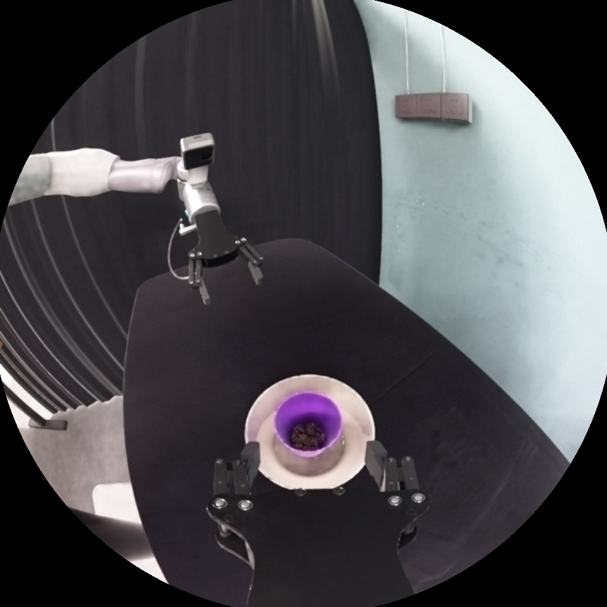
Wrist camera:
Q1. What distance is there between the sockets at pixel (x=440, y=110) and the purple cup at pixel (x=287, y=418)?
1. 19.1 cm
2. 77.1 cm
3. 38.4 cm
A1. 2.

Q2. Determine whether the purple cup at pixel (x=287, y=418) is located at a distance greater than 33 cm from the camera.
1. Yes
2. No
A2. 2.

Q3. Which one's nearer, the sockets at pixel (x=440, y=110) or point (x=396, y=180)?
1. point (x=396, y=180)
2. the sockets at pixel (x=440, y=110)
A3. 2.

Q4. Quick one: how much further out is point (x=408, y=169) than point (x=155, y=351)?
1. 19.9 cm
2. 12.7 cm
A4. 1.

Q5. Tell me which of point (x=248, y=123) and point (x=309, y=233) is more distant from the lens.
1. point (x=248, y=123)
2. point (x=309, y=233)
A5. 2.

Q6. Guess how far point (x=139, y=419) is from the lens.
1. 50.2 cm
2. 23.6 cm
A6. 2.

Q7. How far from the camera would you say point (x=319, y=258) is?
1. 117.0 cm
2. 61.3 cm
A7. 2.

